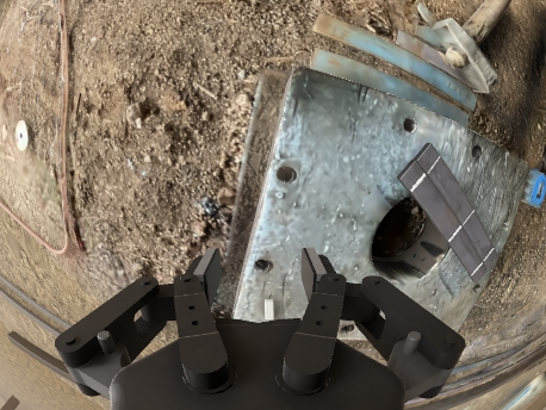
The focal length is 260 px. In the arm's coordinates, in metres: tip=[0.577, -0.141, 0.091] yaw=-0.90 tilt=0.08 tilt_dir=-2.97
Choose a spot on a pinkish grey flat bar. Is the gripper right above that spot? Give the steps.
Pinkish grey flat bar: at (426, 55)
Spot straight below the gripper: (265, 213)
Offset right in the picture ≈ 0.208 m
Offset up in the picture ≈ 0.181 m
Picture right, in the arm's axes = (cos(yaw), sin(yaw)) = (cos(-0.90), sin(-0.90)) = (0.622, -0.783)
Picture up, in the arm's axes = (-sin(yaw), cos(yaw)) = (0.783, 0.622)
Move = offset right * picture right + offset up * picture up = 0.208 * (0.622, -0.783) + 0.181 * (0.783, 0.622) = (0.271, -0.050) m
Goal = tip + move = (0.577, -0.141) + (0.271, -0.050) = (0.848, -0.191) m
Distance to move = sqrt(0.271^2 + (-0.050)^2) = 0.276 m
Lined up (within 0.02 m)? 0.276 >= 0.02, so no
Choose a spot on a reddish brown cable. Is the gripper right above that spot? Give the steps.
Reddish brown cable: at (64, 92)
Spot straight below the gripper: (265, 213)
Offset right in the picture ≈ -0.288 m
Offset up in the picture ≈ 0.153 m
Picture right, in the arm's axes = (cos(yaw), sin(yaw)) = (cos(-0.90), sin(-0.90)) = (0.622, -0.783)
Picture up, in the arm's axes = (-sin(yaw), cos(yaw)) = (0.783, 0.622)
Move = offset right * picture right + offset up * picture up = -0.288 * (0.622, -0.783) + 0.153 * (0.783, 0.622) = (-0.059, 0.321) m
Goal = tip + move = (0.577, -0.141) + (-0.059, 0.321) = (0.518, 0.180) m
Distance to move = sqrt((-0.059)^2 + 0.321^2) = 0.326 m
Lined up (within 0.02 m)? 0.326 >= 0.02, so no
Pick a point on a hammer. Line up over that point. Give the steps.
Hammer: at (477, 70)
Spot straight below the gripper: (265, 213)
Offset right in the picture ≈ 0.274 m
Offset up in the picture ≈ 0.165 m
Picture right, in the arm's axes = (cos(yaw), sin(yaw)) = (cos(-0.90), sin(-0.90)) = (0.622, -0.783)
Picture up, in the arm's axes = (-sin(yaw), cos(yaw)) = (0.783, 0.622)
Move = offset right * picture right + offset up * picture up = 0.274 * (0.622, -0.783) + 0.165 * (0.783, 0.622) = (0.300, -0.112) m
Goal = tip + move = (0.577, -0.141) + (0.300, -0.112) = (0.877, -0.253) m
Distance to move = sqrt(0.300^2 + (-0.112)^2) = 0.320 m
Lined up to begin with (within 0.02 m)? 0.320 >= 0.02, so no
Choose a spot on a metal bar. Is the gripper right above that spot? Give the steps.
Metal bar: at (451, 228)
Spot straight below the gripper: (265, 213)
Offset right in the picture ≈ 0.207 m
Offset up in the picture ≈ -0.021 m
Picture right, in the arm's axes = (cos(yaw), sin(yaw)) = (cos(-0.90), sin(-0.90)) = (0.622, -0.783)
Picture up, in the arm's axes = (-sin(yaw), cos(yaw)) = (0.783, 0.622)
Move = offset right * picture right + offset up * picture up = 0.207 * (0.622, -0.783) + (-0.021) * (0.783, 0.622) = (0.112, -0.175) m
Goal = tip + move = (0.577, -0.141) + (0.112, -0.175) = (0.689, -0.316) m
Distance to move = sqrt(0.112^2 + (-0.175)^2) = 0.208 m
Lined up (within 0.02 m)? 0.208 >= 0.02, so no
